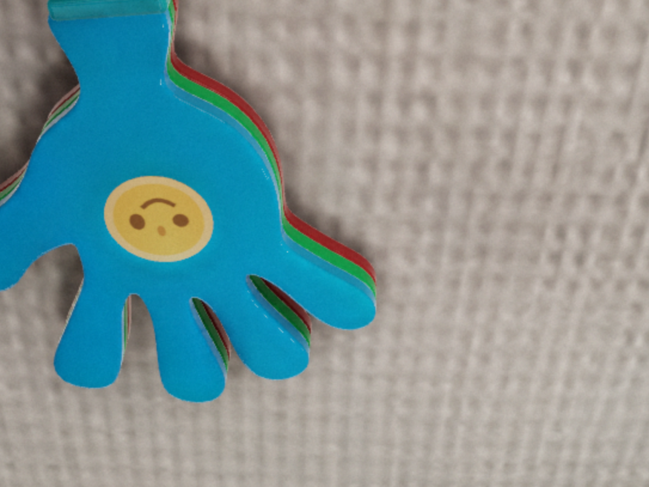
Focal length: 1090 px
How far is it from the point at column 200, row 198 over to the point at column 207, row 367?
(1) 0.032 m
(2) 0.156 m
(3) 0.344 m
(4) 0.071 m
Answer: (4)
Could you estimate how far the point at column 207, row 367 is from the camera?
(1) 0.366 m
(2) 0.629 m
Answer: (1)
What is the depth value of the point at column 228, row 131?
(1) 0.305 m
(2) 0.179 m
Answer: (1)
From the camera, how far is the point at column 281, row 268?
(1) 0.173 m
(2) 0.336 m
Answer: (2)
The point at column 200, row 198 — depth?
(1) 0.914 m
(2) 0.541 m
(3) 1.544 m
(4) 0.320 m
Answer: (4)
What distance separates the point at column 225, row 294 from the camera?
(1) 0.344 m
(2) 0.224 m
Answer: (1)
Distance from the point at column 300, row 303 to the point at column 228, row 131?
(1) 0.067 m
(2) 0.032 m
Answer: (1)
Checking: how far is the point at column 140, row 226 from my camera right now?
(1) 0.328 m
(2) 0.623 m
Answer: (1)
